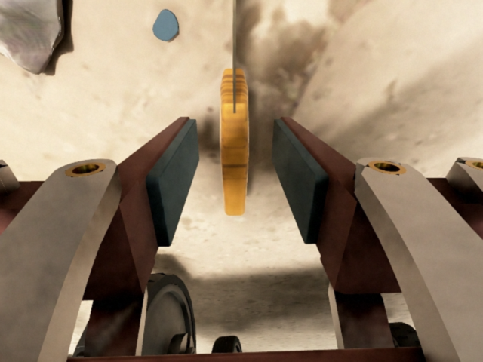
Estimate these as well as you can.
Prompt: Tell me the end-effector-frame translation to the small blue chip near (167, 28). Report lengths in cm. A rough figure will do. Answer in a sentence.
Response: In the gripper frame, the offset from the fingertips to the small blue chip near (167, 28) is 3 centimeters left, 5 centimeters up and 3 centimeters forward.

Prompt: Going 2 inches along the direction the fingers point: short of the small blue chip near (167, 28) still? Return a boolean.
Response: False

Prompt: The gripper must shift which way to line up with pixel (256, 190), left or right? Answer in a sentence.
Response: With the gripper as reference, pixel (256, 190) sits to the right.

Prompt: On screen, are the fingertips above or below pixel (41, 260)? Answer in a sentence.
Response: In the photo, the fingertips are above pixel (41, 260).

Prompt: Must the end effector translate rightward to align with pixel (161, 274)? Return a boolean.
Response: False

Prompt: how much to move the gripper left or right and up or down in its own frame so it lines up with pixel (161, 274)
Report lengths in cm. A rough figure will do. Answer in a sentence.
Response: The alignment correction needed for pixel (161, 274) in the gripper frame is 8 centimeters left and 17 centimeters down.

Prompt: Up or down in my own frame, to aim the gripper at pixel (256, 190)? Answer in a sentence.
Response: In gripper coordinates, pointing straight at pixel (256, 190) requires the gripper to move down.

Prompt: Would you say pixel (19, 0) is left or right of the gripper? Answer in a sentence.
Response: With respect to the fingers, pixel (19, 0) is located on the left.

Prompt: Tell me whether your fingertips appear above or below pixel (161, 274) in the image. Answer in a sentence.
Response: The fingertips appear above pixel (161, 274) in the image.

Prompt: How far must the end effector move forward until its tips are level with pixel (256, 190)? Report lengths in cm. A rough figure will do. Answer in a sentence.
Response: Along the tool axis, pixel (256, 190) sits beyond the tool tip by 7 centimeters.

